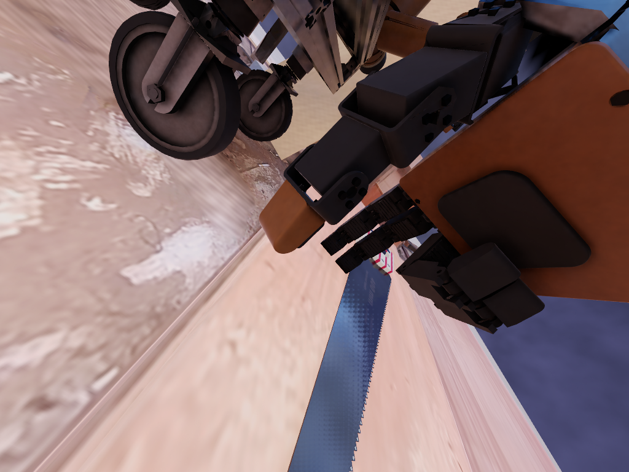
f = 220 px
### Which of the surface at (596, 182) or the hand saw at pixel (336, 439) is the shorter distance from the camera?
the surface at (596, 182)

### Does the camera see the surface at (179, 109) from a shorter distance than the surface at (403, 228)?
no

### depth from camera for the surface at (203, 33)
(in inches) No need to be exact. Say it as you would aloud.
ten inches

### Can you tell how far the surface at (222, 323) is from the camera (inches)? No need to be exact. Say it as you would aloud.
five inches

### Camera distance of the surface at (154, 54) (inches)? No need to be exact. Say it as you would aloud.
eleven inches

### Give me the range from the camera to the surface at (442, 61). (in inches) No need to be exact. Say it as you would aloud.
four inches

### What is the direct line distance between the hand saw at pixel (336, 439) and the surface at (403, 228) (inches)? No need to be exact. Say it as you would aloud.
seven inches

### How far apart are the surface at (442, 61) and the surface at (154, 54) in real space, point to point (inches)? No need to be exact. Say it as you would aloud.
fourteen inches

